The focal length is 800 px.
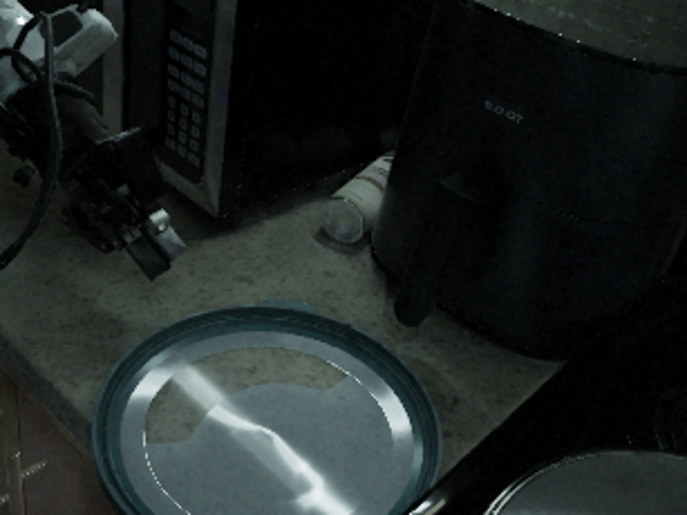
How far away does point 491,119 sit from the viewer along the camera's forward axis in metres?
0.652

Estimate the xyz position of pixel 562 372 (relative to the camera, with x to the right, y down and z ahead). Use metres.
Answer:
(0.173, 0.090, 0.625)

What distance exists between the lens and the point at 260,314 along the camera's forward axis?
71.0 centimetres

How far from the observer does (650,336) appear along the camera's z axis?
2.305ft

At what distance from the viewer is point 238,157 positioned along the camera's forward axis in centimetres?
77.4

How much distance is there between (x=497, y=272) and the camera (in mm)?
697

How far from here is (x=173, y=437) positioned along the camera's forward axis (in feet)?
1.970

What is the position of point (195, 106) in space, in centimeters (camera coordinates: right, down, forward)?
(-13.9, -14.3, 75.0)

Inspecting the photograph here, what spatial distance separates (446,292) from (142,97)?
1.193ft

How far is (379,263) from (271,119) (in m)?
0.180

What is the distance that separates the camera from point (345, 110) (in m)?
0.861

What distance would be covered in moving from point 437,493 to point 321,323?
0.234 meters

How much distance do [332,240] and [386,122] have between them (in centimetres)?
17.6

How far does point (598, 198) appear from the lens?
0.629 metres

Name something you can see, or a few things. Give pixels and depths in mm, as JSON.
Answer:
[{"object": "air fryer", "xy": [538, 303], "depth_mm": 689}]
